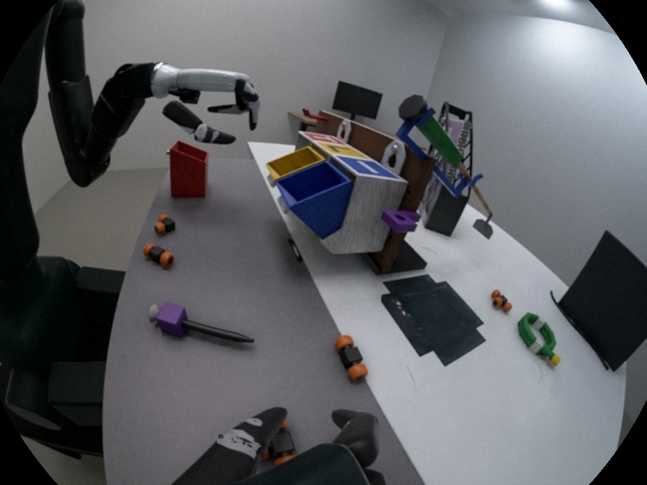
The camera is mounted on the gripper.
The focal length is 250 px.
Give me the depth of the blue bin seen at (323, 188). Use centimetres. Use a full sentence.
The depth of the blue bin seen at (323, 188) is 33.6 cm.
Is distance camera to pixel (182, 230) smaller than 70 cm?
Yes.
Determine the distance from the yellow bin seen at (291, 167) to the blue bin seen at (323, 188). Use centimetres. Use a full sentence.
A string stretched from the yellow bin seen at (291, 167) to the blue bin seen at (323, 188) would measure 8.1 cm.
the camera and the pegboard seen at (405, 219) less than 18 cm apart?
No.
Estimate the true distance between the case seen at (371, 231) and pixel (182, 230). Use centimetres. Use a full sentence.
A straight line from the case seen at (371, 231) to pixel (182, 230) would be 27.8 cm long.
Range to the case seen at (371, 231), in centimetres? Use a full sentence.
From where the picture was taken, the case seen at (371, 231) is about 31.3 cm away.
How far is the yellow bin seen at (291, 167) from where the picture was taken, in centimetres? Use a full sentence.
Relative to the camera, the yellow bin seen at (291, 167) sits at a depth of 38.0 cm.
